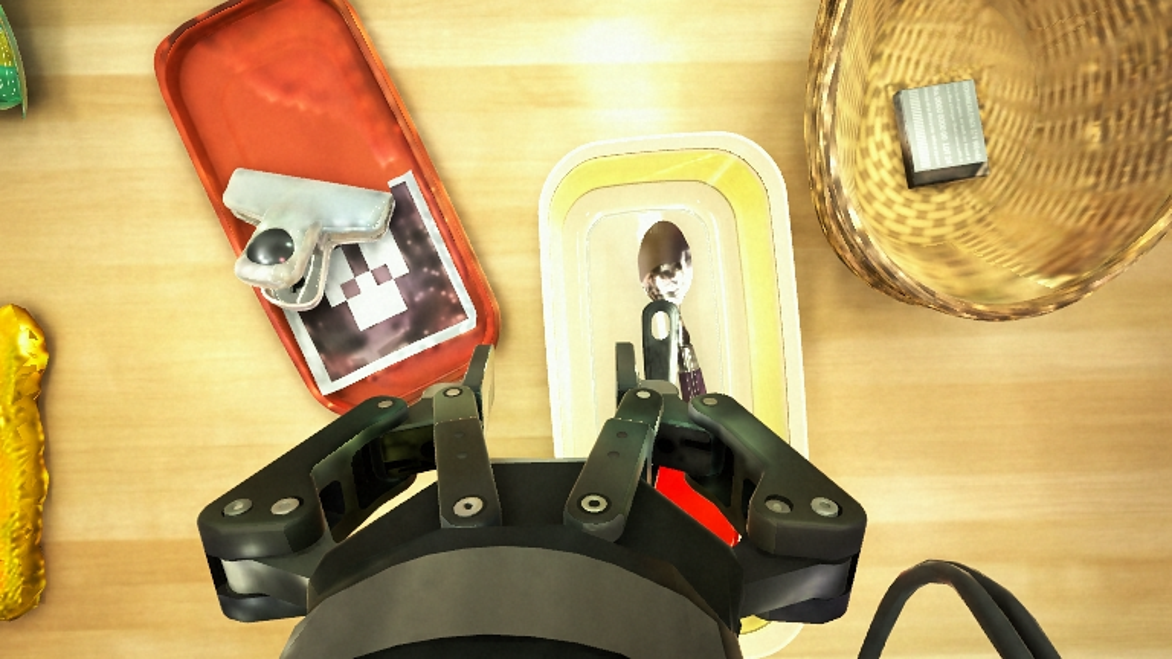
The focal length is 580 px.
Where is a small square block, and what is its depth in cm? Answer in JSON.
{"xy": [927, 144], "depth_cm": 29.5}
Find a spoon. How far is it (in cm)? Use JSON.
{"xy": [670, 278], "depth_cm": 32.1}
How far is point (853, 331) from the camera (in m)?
0.329
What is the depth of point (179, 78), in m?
0.321
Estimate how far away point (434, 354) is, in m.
0.327
